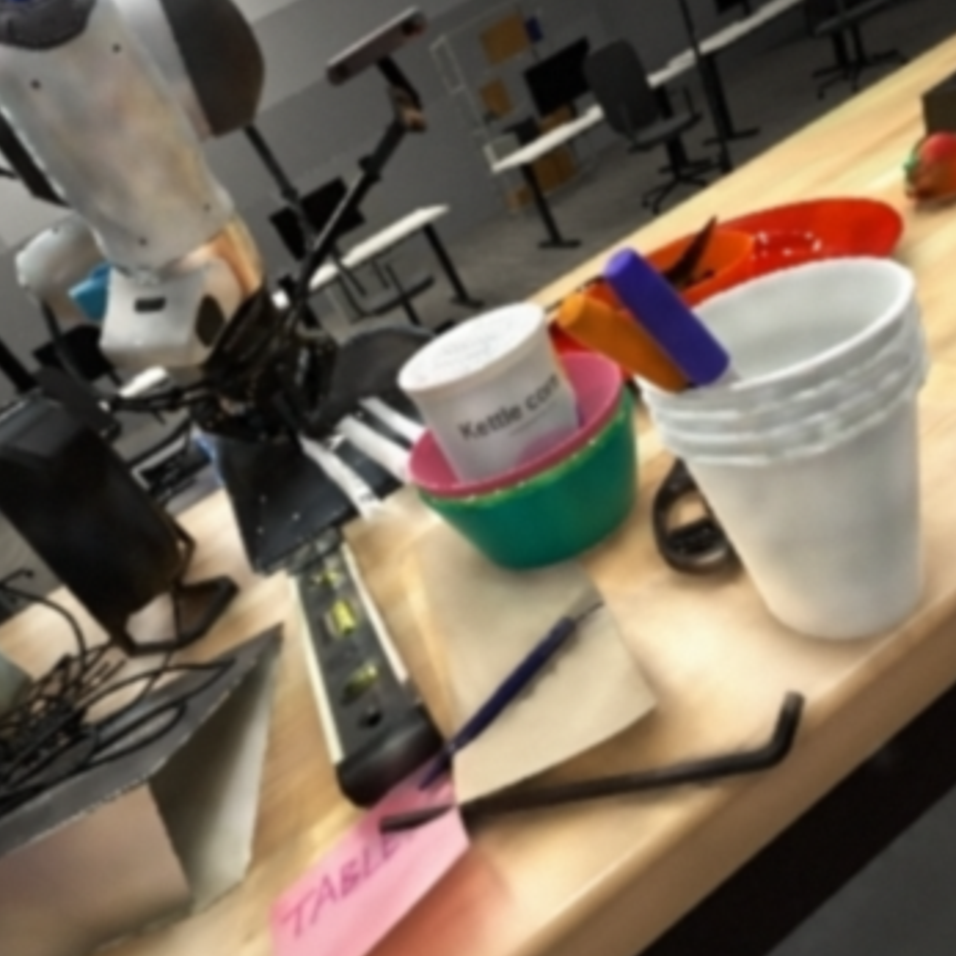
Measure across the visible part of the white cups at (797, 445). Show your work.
Physical size ~ 12.6 cm
Endpoints: (765, 276), (834, 638)
Size in pixels = sqrt((834 - 765)**2 + (638 - 276)**2) = 369 px
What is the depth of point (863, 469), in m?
0.185
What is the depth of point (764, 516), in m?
0.203
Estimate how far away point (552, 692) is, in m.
0.263
